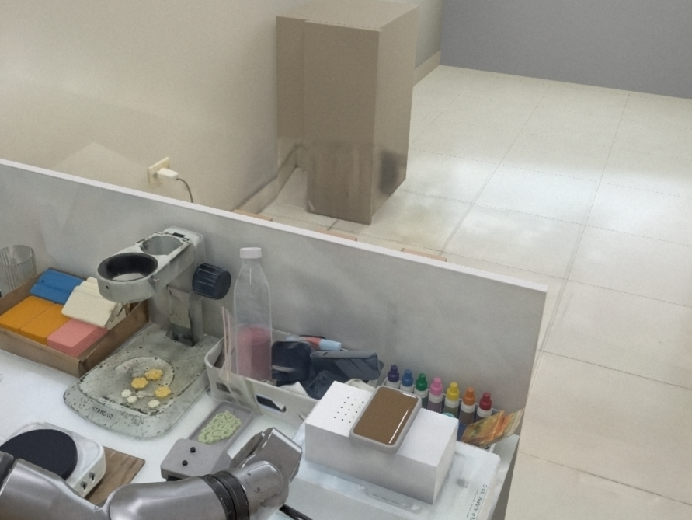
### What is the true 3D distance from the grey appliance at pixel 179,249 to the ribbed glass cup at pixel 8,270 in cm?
38.4 cm

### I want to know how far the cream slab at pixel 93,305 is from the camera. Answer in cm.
124.5 cm

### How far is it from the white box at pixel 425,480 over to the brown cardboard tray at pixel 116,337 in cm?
59.8 cm

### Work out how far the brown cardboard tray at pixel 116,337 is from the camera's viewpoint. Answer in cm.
121.3 cm

